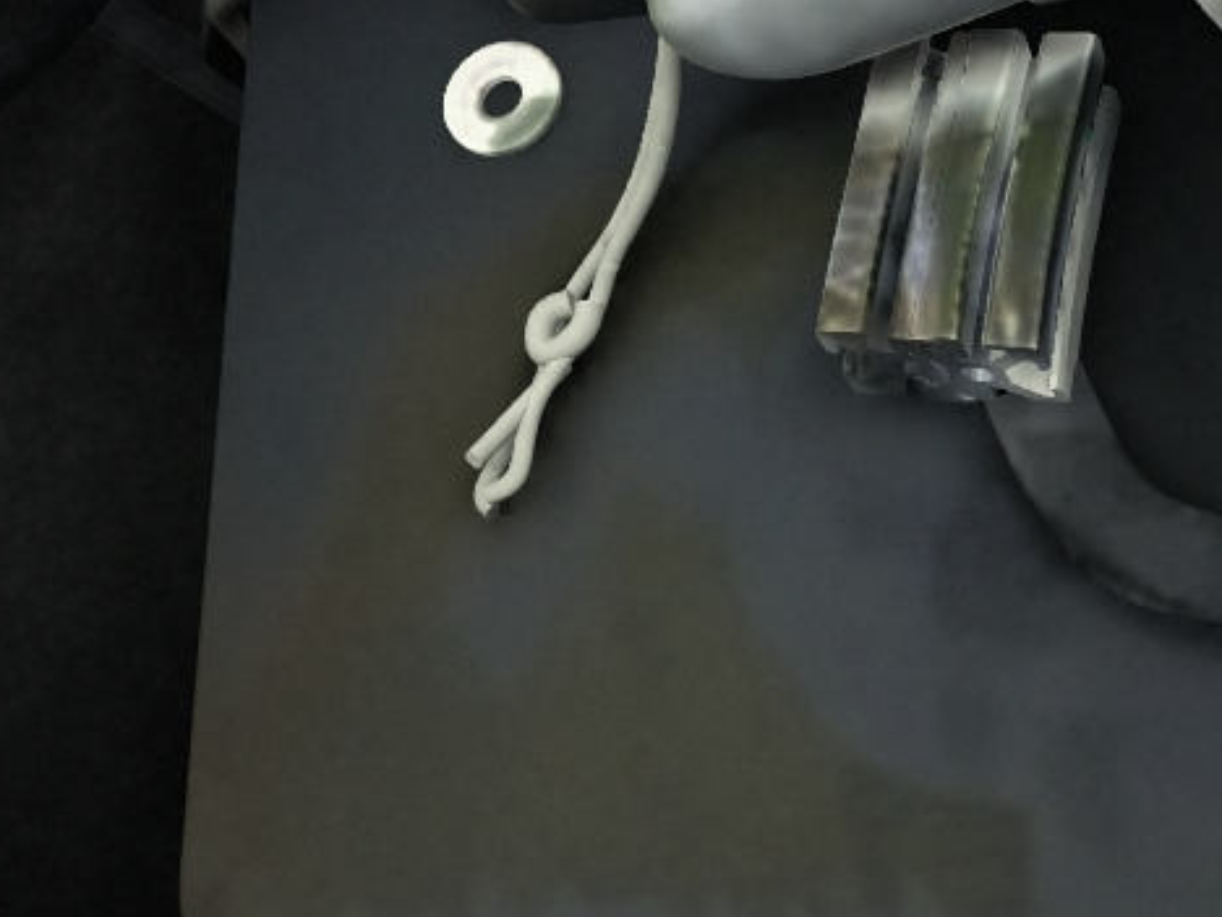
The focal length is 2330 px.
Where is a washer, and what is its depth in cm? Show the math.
Location: (468, 124)
Endpoints: (459, 142), (546, 54)
Span in pixels = √((546 − 459)² + (142 − 54)²) = 124 px
Physical span ≈ 1.9 cm
Depth = focal length × physical span / span in pixels = 2330 × 1.9 / 124 = 35.7 cm
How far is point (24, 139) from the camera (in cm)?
147.9
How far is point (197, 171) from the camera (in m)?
1.441
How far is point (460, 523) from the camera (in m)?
0.347
